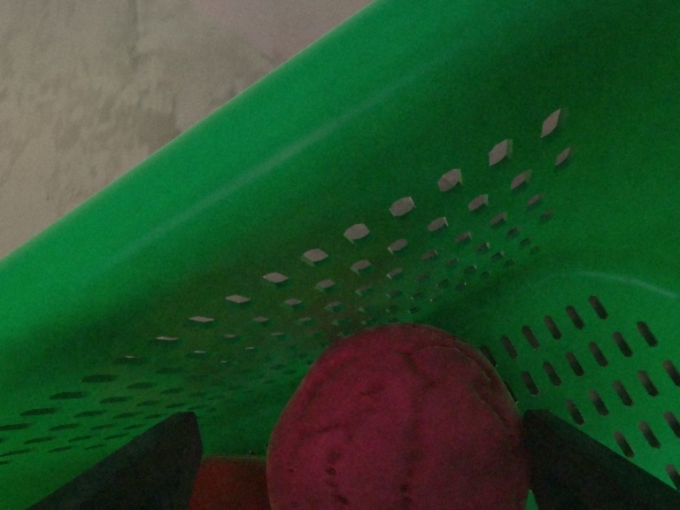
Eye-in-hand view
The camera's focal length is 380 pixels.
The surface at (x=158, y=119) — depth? About 18.0 cm.
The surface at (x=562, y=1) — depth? About 3.5 cm.
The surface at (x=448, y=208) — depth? About 6.1 cm.
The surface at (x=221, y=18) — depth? About 17.6 cm.
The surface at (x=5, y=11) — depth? About 22.5 cm.
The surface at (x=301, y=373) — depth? About 13.0 cm.
